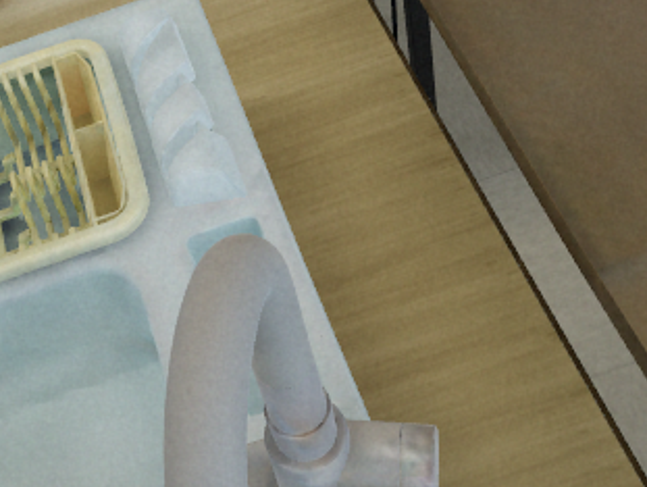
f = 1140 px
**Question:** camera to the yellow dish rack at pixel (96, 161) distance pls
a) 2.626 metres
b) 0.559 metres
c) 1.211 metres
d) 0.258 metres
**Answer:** b

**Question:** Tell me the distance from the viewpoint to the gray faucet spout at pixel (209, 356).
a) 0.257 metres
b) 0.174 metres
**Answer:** a

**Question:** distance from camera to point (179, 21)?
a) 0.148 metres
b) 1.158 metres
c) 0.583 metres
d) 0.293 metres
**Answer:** c

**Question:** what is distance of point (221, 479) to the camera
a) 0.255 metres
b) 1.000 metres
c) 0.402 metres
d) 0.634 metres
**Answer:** a

